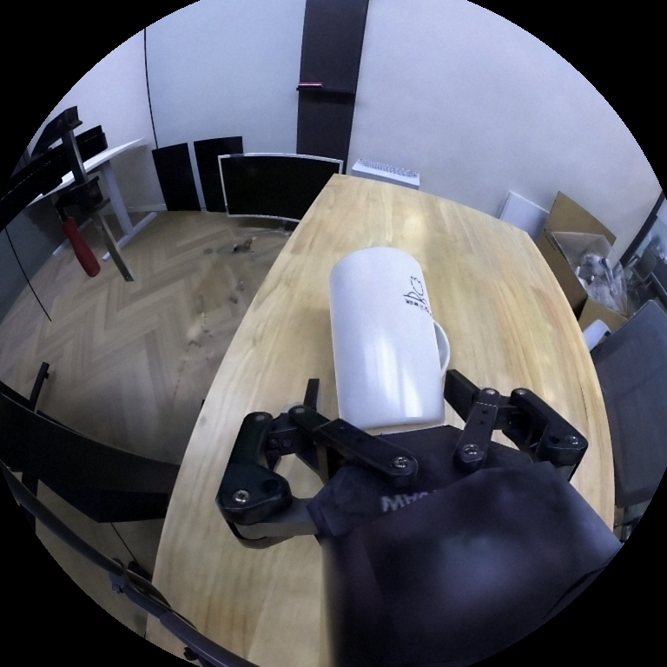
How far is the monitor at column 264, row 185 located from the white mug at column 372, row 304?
140.8 centimetres
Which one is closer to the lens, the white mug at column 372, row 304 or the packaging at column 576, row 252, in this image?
The white mug
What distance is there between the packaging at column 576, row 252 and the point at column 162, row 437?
208.9 centimetres
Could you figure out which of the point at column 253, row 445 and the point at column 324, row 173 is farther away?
The point at column 324, row 173
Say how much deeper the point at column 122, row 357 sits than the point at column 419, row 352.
73.4 centimetres
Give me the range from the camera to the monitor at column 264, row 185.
121.0 centimetres
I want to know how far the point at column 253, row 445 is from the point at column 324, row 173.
132.0 centimetres
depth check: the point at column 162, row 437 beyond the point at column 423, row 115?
No
